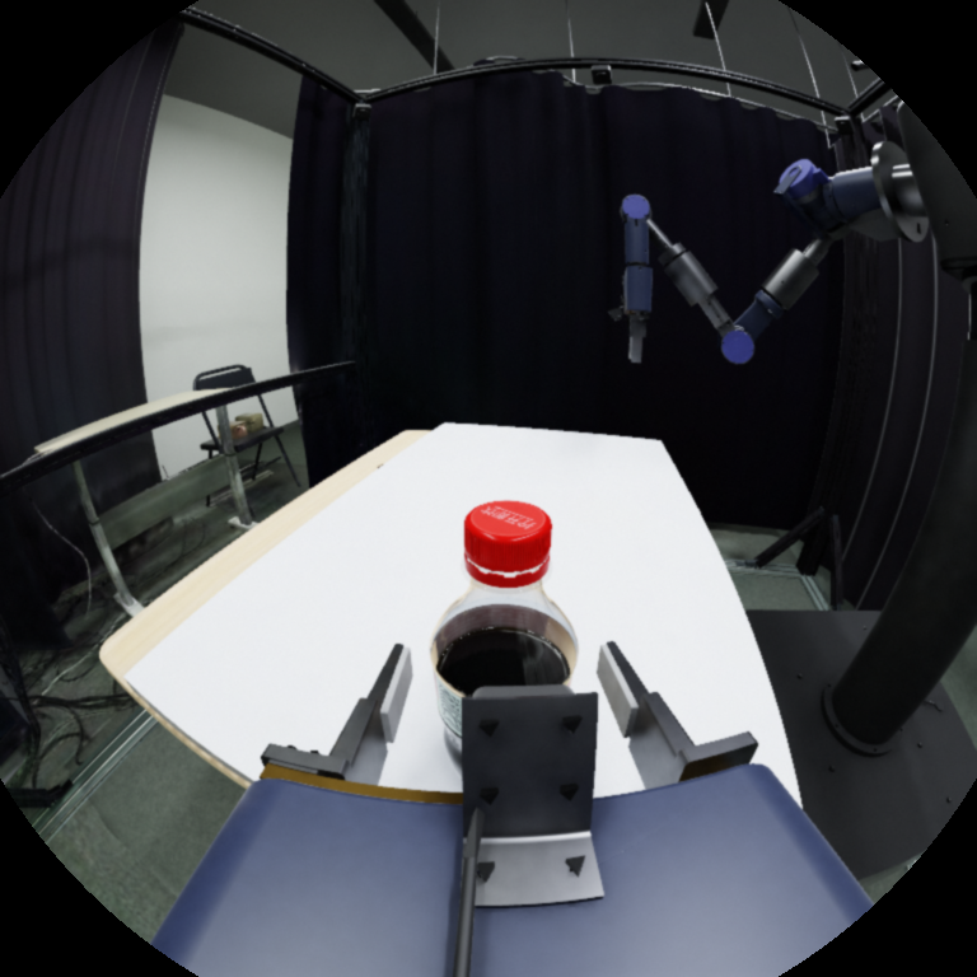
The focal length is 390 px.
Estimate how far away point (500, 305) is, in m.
1.371
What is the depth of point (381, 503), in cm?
51.0
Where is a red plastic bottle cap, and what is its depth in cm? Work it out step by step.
Position in the image: (515, 550)
Endpoints: (464, 536), (551, 536)
Span in the image = 551 - 464 = 87 px
Actual span ≈ 2.8 cm
Distance from the camera = focal length × actual span / span in the image = 390 × 2.8 / 87 = 12.6 cm
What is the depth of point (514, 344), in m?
1.443
